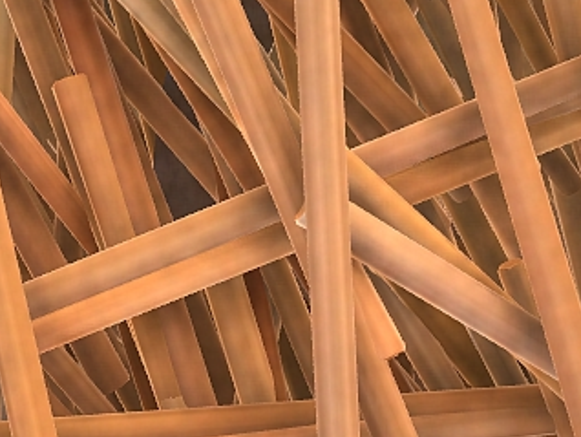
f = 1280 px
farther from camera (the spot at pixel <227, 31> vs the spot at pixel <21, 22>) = The spot at pixel <21, 22>.
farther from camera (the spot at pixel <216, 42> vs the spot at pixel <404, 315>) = The spot at pixel <404, 315>.
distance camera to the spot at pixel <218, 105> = 22.3 cm.
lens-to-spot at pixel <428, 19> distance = 22.6 cm.
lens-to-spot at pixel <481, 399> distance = 22.1 cm.
